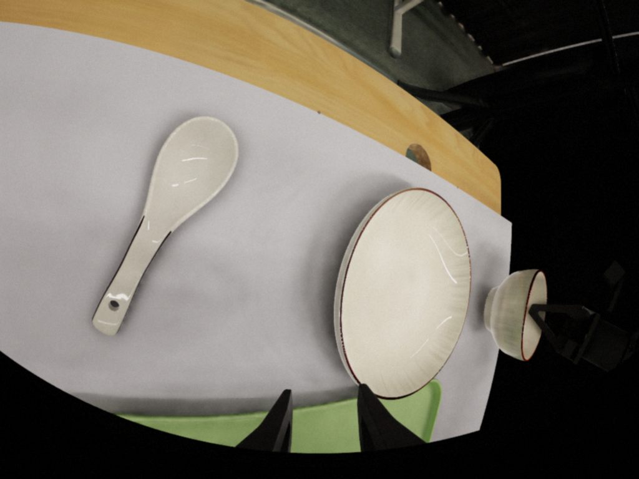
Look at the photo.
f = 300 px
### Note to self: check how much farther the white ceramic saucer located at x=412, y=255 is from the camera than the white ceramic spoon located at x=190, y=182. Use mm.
103 mm

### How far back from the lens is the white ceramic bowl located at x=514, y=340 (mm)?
282 mm

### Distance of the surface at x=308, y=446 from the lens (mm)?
207 mm

